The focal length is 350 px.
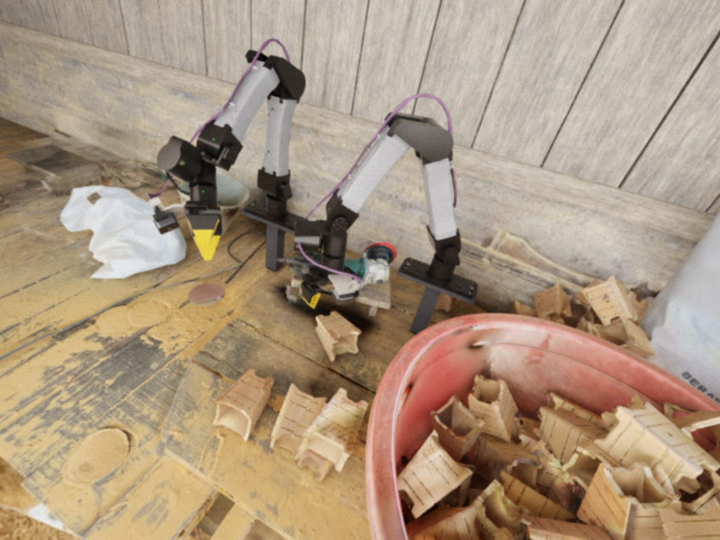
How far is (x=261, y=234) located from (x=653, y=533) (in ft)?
4.092

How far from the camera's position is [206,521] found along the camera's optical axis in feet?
2.080

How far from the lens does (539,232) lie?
108.9cm

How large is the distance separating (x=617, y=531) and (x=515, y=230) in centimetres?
80.7

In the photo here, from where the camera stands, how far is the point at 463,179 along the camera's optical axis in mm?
1101

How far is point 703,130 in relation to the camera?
0.843 metres

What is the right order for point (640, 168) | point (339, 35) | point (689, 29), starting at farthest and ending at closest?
point (339, 35)
point (640, 168)
point (689, 29)

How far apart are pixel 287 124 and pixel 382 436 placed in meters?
0.769

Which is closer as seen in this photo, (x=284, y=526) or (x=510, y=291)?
(x=284, y=526)

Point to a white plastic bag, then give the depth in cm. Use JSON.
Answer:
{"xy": [121, 213], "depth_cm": 98.9}

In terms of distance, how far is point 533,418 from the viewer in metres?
0.838

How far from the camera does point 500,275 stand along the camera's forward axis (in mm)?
1159

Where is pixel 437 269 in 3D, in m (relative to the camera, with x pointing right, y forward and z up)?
(0.198, 0.900, 0.001)

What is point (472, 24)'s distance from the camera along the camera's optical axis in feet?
2.979

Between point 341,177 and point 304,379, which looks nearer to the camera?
point 304,379

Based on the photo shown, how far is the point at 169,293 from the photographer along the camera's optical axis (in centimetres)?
98.6

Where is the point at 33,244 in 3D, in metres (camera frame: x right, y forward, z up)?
(-1.031, 1.046, 0.082)

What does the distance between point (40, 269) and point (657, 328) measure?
1668 millimetres
